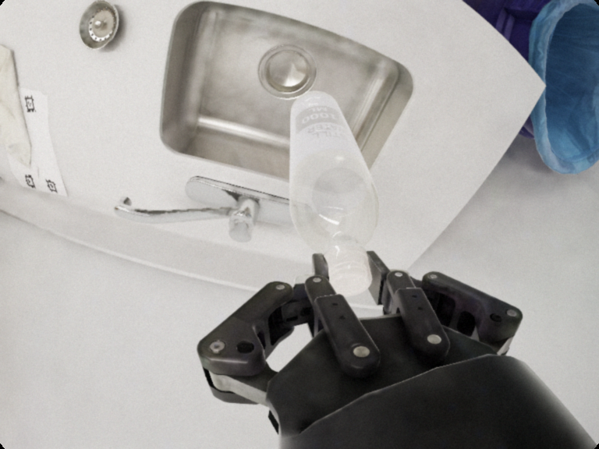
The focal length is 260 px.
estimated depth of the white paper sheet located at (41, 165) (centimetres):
38.3
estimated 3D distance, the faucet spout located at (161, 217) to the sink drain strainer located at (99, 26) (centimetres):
32.9
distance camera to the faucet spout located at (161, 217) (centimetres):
34.3
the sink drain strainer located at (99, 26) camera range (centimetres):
21.4
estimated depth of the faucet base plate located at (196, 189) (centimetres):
44.6
